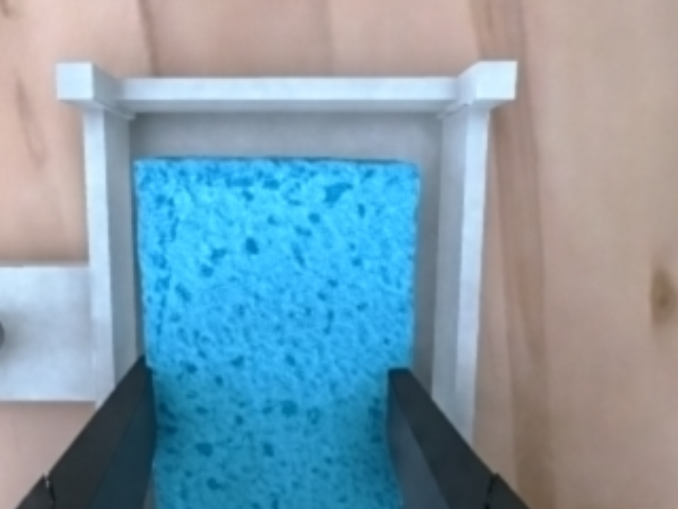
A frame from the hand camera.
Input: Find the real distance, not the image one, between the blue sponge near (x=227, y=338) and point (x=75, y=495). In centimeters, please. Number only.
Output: 4.1
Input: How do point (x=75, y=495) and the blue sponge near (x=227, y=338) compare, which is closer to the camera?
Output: point (x=75, y=495)
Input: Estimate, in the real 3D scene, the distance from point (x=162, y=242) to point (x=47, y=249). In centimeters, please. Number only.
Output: 5.8
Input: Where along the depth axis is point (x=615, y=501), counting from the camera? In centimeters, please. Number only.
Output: 16.1
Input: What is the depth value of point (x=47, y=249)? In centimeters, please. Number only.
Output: 12.6
